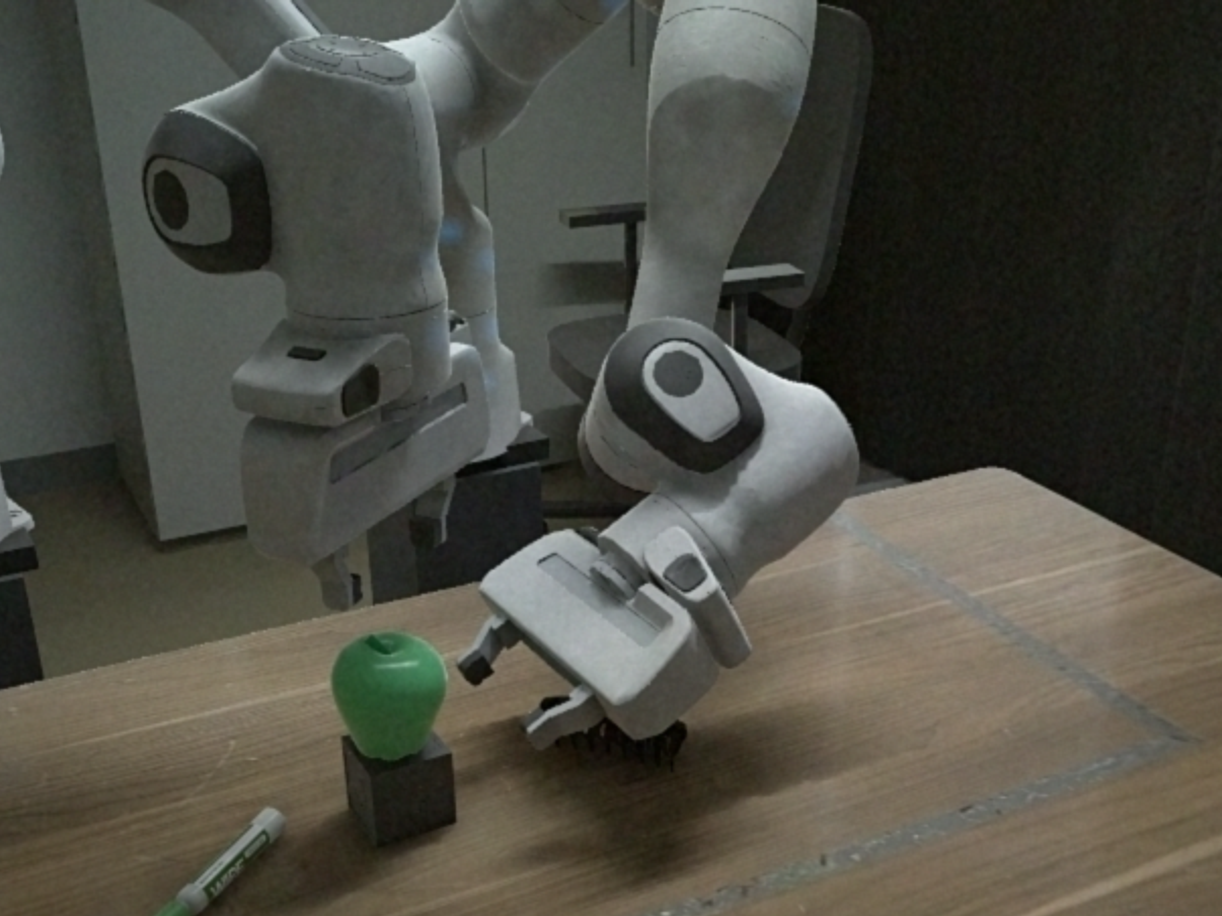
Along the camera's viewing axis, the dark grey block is 37.8 in out.
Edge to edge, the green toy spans 2.7 in.
